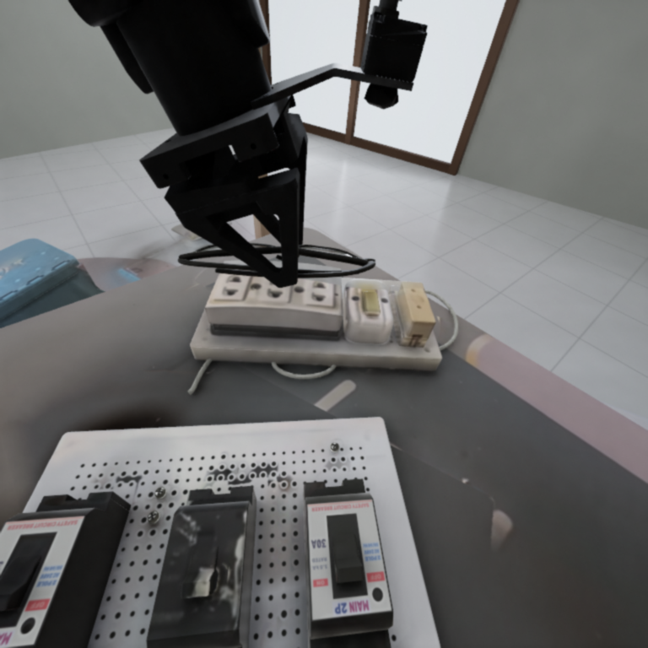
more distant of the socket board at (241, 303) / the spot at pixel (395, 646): The socket board at (241, 303).
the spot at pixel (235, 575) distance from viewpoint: 11.7 cm.
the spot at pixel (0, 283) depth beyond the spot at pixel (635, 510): 26.6 cm.
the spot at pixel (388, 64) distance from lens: 14.4 cm.
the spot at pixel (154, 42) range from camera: 12.8 cm.
